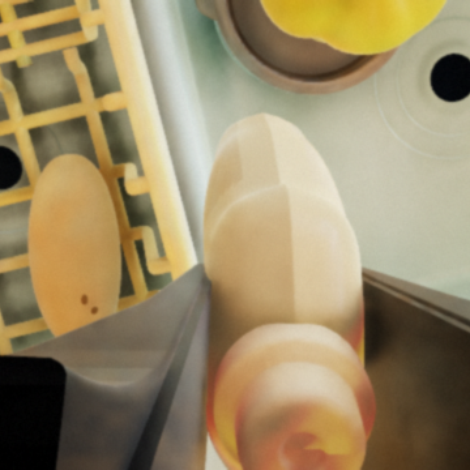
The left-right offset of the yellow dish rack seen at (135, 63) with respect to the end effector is 0.030 m left.
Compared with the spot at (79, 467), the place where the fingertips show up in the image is higher.
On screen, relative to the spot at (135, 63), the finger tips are lower.
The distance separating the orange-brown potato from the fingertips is 0.112 m.
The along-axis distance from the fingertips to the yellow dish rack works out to 0.081 m.
